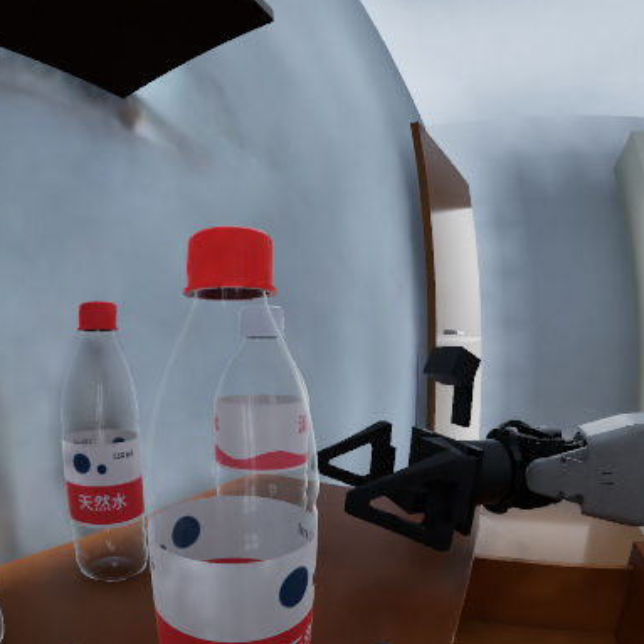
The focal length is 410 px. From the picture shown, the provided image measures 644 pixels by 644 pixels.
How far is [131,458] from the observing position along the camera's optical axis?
0.267 m

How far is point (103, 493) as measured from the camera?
245 millimetres

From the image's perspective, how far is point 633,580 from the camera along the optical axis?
313 millimetres

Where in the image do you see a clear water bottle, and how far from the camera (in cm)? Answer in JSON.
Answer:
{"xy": [212, 612], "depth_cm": 10.2}

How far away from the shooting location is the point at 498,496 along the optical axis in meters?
0.302

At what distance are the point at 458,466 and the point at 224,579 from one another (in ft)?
0.598

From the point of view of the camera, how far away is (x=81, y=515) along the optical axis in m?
0.240

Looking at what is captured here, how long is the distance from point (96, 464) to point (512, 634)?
48.7cm

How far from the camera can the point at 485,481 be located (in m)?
0.293

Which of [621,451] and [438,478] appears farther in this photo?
[621,451]

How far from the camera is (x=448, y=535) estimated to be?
0.238m

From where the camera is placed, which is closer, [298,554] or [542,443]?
[298,554]

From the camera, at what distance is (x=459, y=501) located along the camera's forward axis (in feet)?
0.791

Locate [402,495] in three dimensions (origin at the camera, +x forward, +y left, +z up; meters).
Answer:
(0.320, -0.072, -0.142)

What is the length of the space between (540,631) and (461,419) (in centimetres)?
32.4

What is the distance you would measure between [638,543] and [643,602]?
0.083m

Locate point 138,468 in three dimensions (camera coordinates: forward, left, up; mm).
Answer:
(276, 138, -110)

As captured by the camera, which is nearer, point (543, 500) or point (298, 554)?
point (298, 554)
